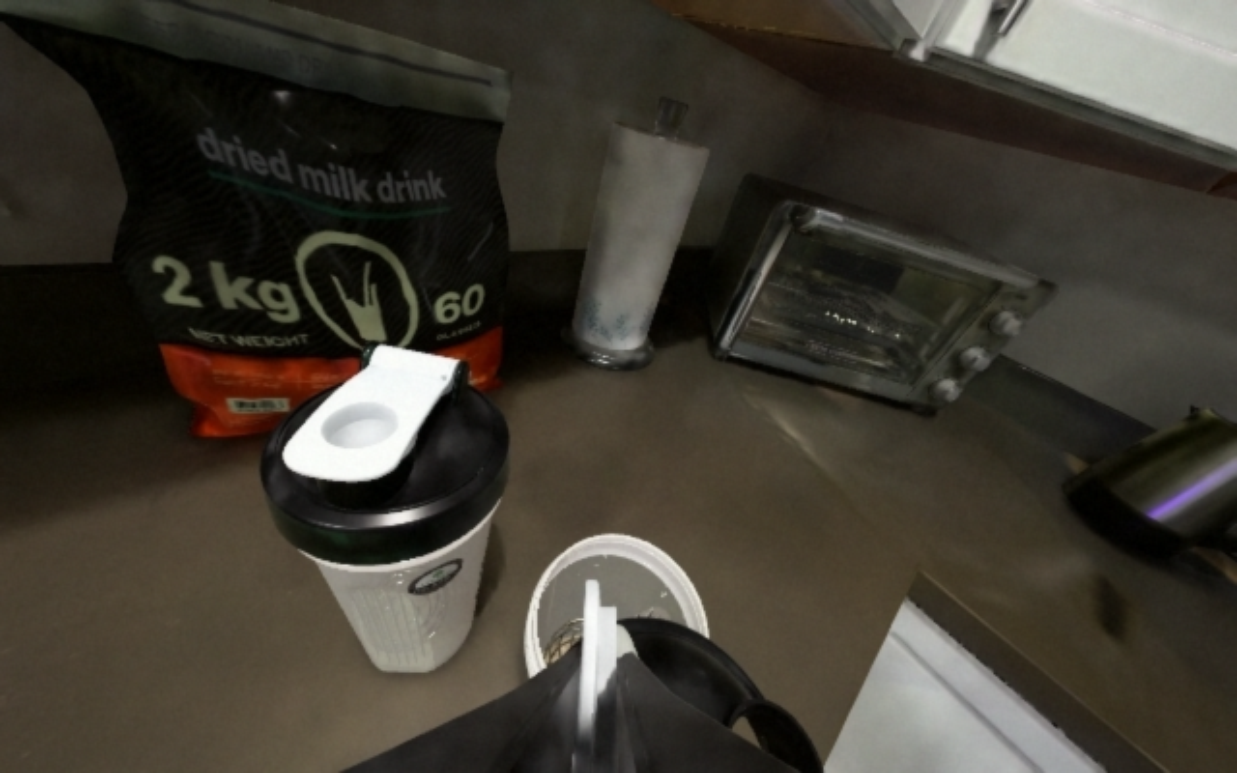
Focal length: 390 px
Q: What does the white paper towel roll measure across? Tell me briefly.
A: About 0.116 m, judging by the image.
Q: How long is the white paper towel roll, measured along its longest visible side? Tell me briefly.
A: Around 0.278 m, longest side.
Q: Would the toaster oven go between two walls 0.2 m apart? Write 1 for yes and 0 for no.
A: 0
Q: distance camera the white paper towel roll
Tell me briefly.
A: Somewhere near 0.548 m.
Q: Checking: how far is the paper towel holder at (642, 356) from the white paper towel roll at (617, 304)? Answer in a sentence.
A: That's roughly 0.108 m.
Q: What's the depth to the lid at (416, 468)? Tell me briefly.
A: Roughly 0.147 m from the viewpoint.
